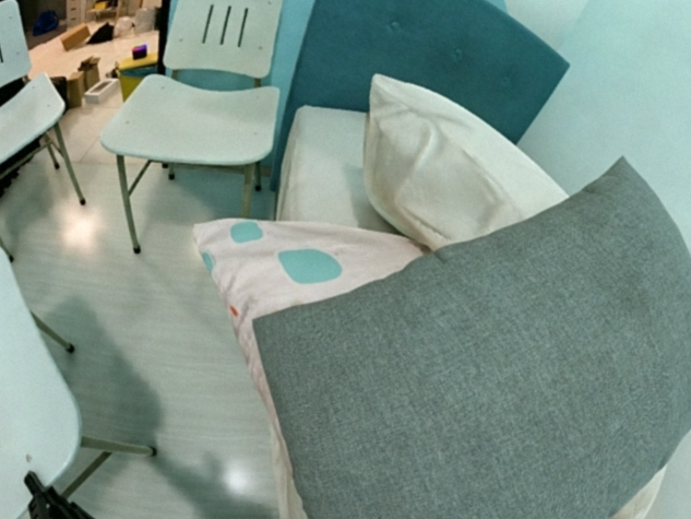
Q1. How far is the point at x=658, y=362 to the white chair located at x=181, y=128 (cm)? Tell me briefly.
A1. About 88.0 centimetres.

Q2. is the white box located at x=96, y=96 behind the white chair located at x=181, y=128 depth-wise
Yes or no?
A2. yes

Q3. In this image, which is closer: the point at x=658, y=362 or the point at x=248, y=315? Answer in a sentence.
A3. The point at x=658, y=362 is nearer the lens.

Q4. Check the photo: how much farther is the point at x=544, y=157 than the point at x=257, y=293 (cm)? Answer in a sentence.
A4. That's about 64.6 centimetres.

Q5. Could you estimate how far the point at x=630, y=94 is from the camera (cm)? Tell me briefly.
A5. Maybe 54.2 centimetres.

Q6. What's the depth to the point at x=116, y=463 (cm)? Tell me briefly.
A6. Looks like 45.9 centimetres.

